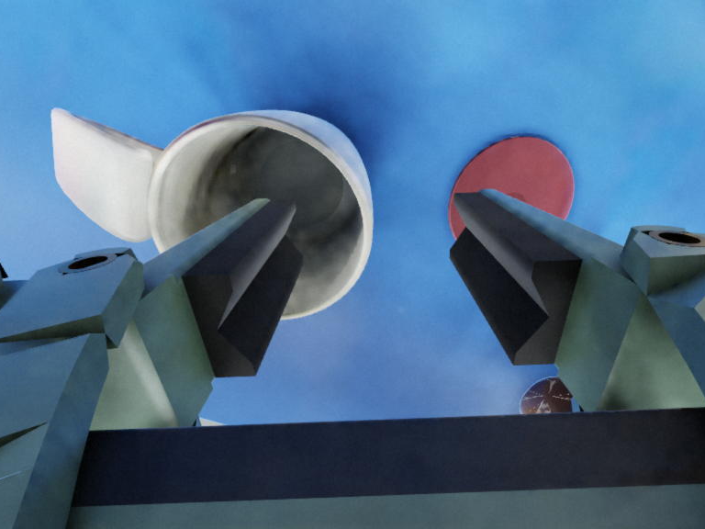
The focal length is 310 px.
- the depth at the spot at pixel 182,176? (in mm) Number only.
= 120
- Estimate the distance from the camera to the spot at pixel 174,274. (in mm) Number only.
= 50
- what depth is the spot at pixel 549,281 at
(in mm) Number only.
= 48
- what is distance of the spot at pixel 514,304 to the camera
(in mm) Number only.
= 60
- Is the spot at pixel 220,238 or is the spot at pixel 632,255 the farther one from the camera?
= spot at pixel 220,238
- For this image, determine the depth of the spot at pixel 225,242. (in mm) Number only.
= 63
